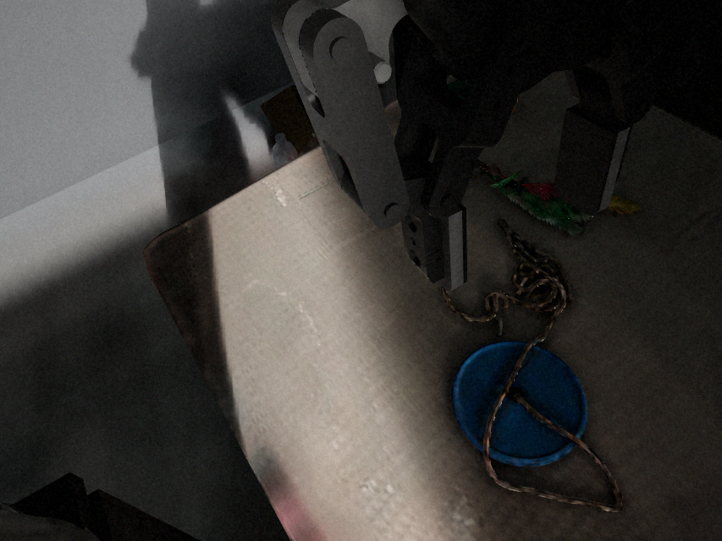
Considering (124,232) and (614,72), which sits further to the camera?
(124,232)

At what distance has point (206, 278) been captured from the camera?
53.5cm

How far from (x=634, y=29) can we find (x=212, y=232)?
499 mm

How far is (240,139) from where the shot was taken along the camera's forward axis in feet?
6.110

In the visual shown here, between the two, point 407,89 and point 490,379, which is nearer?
point 407,89

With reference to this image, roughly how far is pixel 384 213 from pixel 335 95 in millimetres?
38

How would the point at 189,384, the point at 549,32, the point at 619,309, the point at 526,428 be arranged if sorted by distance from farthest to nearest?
the point at 189,384 → the point at 619,309 → the point at 526,428 → the point at 549,32

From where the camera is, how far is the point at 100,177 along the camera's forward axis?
1809 mm

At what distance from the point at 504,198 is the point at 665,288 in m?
0.178

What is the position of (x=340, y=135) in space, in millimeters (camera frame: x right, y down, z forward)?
(-5, -32, 120)

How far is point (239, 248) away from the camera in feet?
1.827

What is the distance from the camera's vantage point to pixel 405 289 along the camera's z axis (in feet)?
1.663

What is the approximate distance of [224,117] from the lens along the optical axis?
195.4 cm

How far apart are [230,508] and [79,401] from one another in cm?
50.4

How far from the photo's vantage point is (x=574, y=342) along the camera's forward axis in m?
0.457

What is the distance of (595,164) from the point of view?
0.185 meters

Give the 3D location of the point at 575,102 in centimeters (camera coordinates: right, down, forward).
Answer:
(26.8, -21.0, 65.0)
